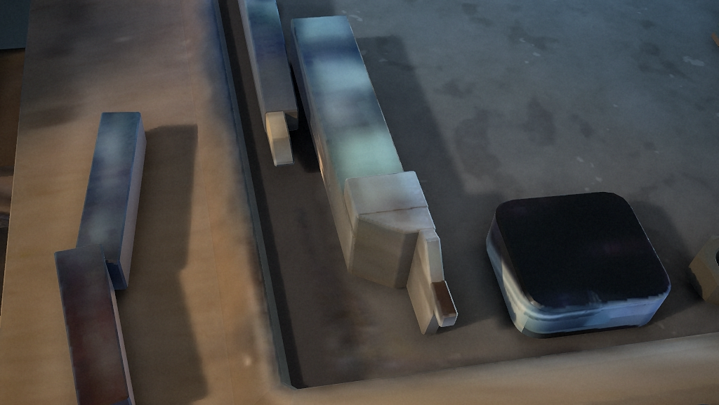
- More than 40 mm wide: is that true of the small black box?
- Yes.
